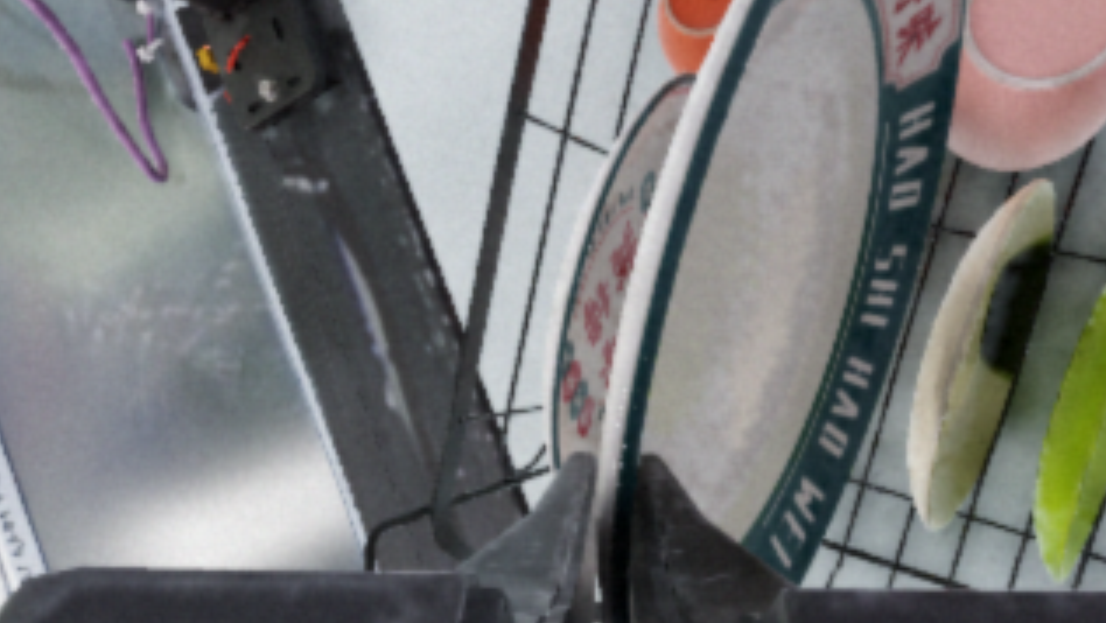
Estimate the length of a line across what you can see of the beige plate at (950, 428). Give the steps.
Physical size ~ 13.2 cm
Opposite edges: (919, 514), (1030, 182)
Size in pixels = sqrt((1030 - 919)**2 + (514 - 182)**2) = 350 px
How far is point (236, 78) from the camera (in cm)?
53.0
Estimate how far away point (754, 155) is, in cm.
17.2
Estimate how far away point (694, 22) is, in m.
0.370
